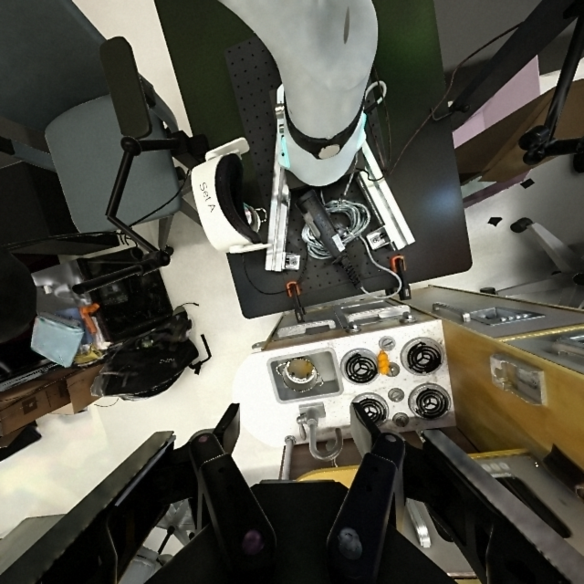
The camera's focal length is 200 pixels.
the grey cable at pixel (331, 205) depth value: 45.7cm
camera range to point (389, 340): 65.0cm
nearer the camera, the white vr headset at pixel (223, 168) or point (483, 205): The white vr headset at pixel (223, 168)
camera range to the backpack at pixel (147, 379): 101.6cm
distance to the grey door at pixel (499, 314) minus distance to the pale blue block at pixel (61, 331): -18.2cm
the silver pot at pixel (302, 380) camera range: 78.1cm
